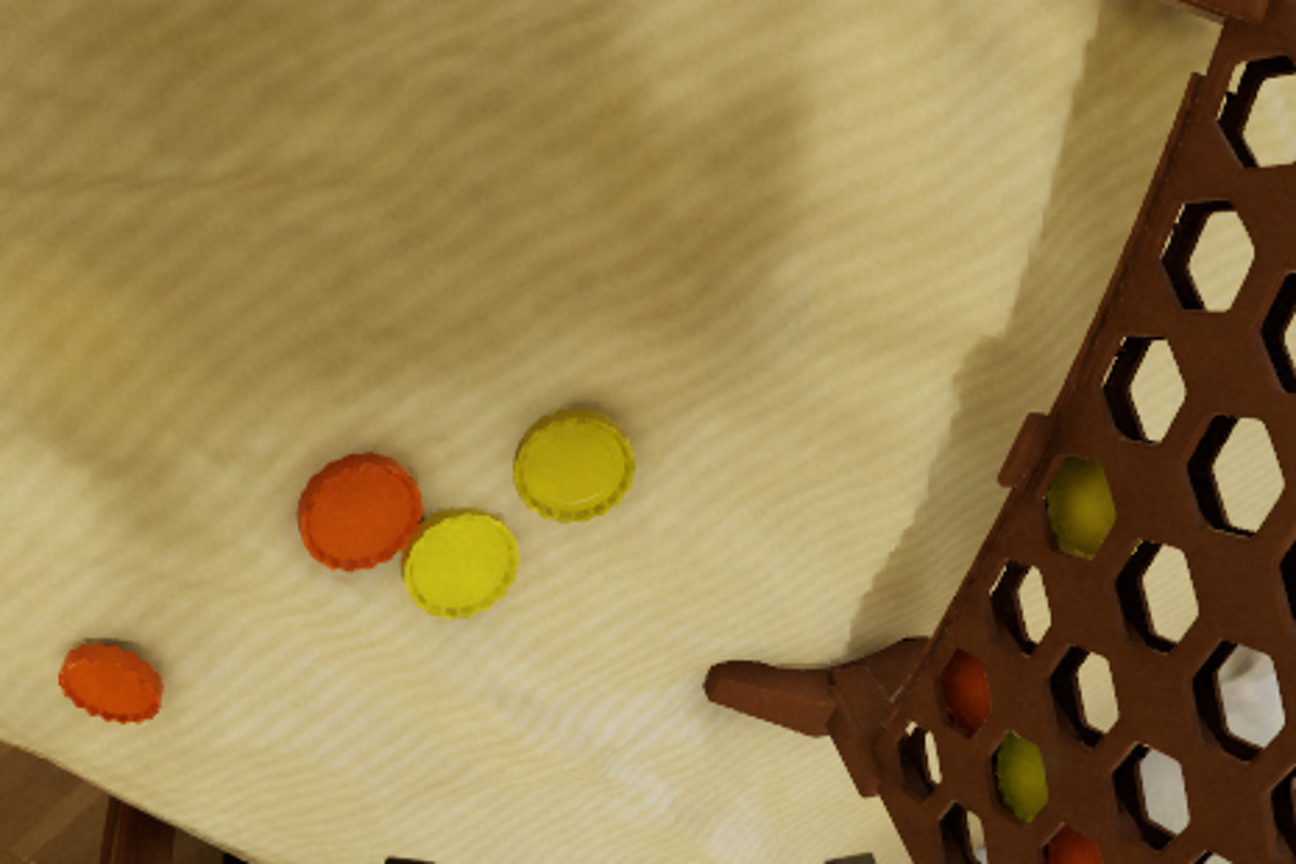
How much is the width of the yellow chip at x=595, y=455?
Approximately 3.2cm.
How much is the width of the red chip at x=374, y=528?
Approximately 3.1cm.
Camera-to-red chip at x=374, y=528 range?
Approximately 21.3cm.
the depth at the yellow chip at x=595, y=455?
Approximately 22.4cm.
